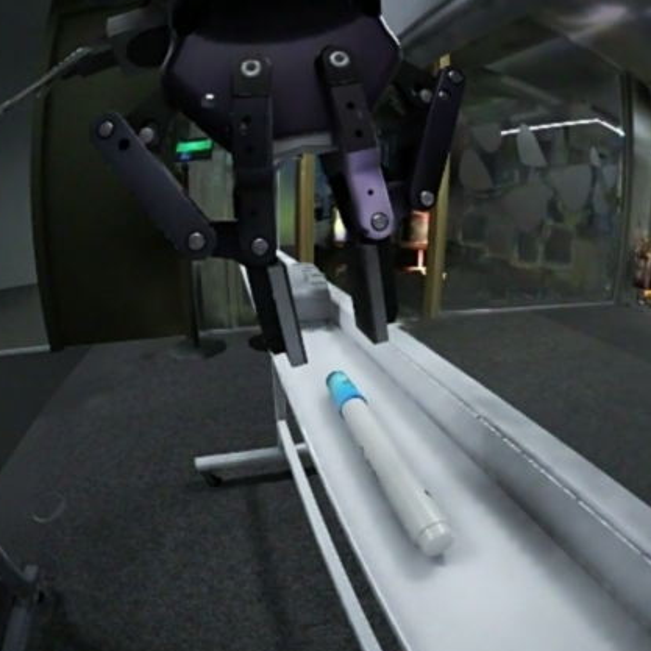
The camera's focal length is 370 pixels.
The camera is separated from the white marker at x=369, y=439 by 16 centimetres.
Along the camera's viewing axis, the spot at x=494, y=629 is 8 centimetres out.
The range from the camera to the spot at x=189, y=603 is 63 centimetres.
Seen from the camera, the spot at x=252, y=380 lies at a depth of 174 centimetres.
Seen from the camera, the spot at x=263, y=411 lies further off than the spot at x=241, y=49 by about 137 centimetres.
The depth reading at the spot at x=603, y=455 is 105 centimetres.
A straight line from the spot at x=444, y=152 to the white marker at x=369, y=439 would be 12 centimetres long.
